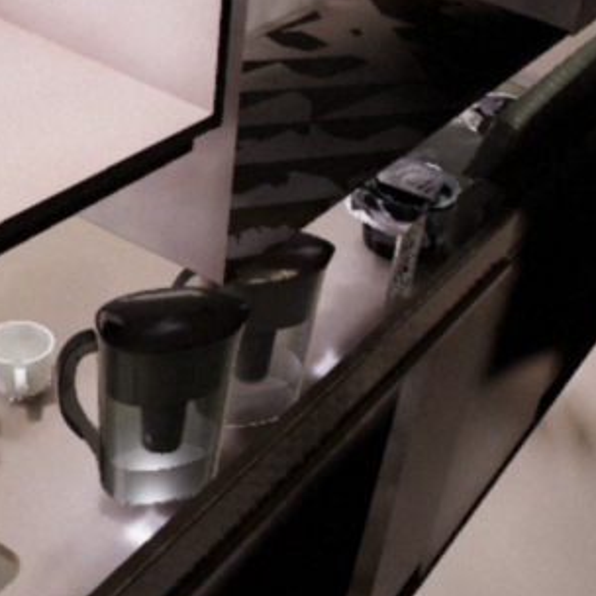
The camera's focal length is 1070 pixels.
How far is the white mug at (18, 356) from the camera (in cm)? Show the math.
Real size: about 10.6 cm
Endpoints: (18, 322), (18, 399)
Size in pixels = 399 - 322 = 77 px
Distance from the camera = focal length * real size / size in pixels = 1070 * 10.6 / 77 = 147.3 cm
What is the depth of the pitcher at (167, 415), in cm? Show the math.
Real size: about 18.8 cm
Endpoints: (63, 417), (225, 415)
Size in pixels = sqrt((225 - 63)^2 + (417 - 415)^2) = 162 px
Distance from the camera = focal length * real size / size in pixels = 1070 * 18.8 / 162 = 124.2 cm
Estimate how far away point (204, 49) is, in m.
0.833
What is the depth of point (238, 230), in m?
1.051
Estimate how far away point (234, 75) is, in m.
0.856
